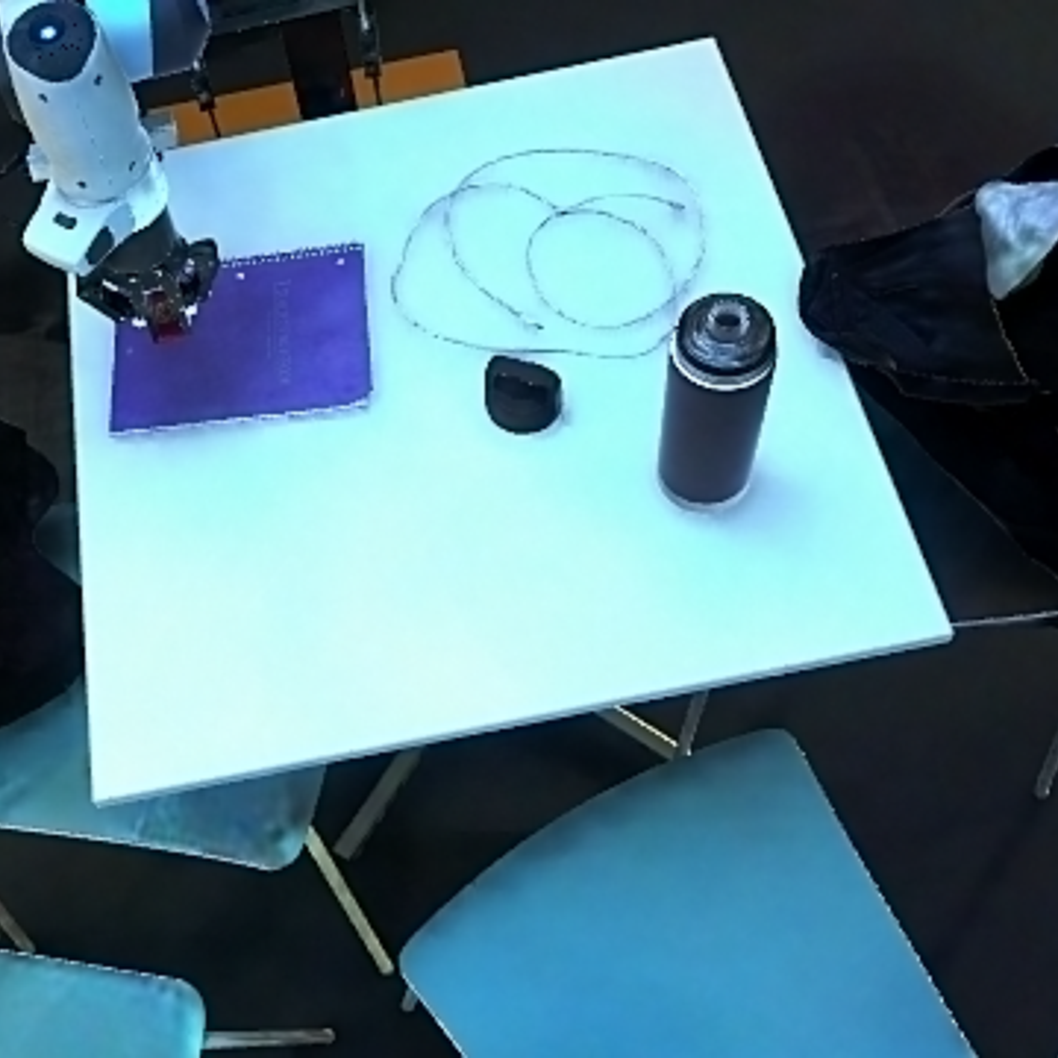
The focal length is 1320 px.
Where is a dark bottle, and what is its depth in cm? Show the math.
Pixel: (727, 433)
Opposite edges: (661, 419), (761, 433)
Apparent size = sqrt((761 - 661)^2 + (433 - 419)^2) = 101 px
True size: about 8.4 cm
Depth = focal length * true size / apparent size = 1320 * 8.4 / 101 = 109.8 cm
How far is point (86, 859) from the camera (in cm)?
189.4
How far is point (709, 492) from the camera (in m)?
1.177
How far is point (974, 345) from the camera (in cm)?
125.0
